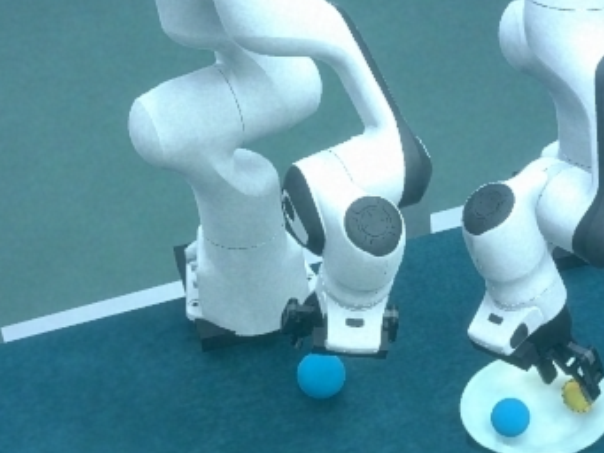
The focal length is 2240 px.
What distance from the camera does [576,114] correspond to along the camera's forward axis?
116.25 inches

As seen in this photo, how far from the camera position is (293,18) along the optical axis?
8.411 feet

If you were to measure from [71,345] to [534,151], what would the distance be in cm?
162.9

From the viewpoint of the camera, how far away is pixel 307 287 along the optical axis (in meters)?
3.056

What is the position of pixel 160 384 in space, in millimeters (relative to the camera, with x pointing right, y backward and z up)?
(-189, -2993, -211)

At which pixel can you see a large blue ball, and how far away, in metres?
(330,381), 2.905 metres

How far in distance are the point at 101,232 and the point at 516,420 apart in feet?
5.670

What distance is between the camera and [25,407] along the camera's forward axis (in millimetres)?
2984

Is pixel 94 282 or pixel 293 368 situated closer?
pixel 293 368

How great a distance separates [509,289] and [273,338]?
0.466 m

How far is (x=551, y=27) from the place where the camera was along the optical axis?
2578 millimetres

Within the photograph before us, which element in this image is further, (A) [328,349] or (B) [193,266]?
(B) [193,266]

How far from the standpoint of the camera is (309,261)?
13.107 ft

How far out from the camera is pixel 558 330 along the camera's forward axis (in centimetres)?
274.3

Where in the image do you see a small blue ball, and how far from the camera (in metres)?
(512,416), 2.819 metres

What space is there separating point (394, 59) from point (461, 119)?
26.3 centimetres

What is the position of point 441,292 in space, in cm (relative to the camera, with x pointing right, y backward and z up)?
(19.2, -308.1, -9.1)

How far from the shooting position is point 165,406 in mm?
2961
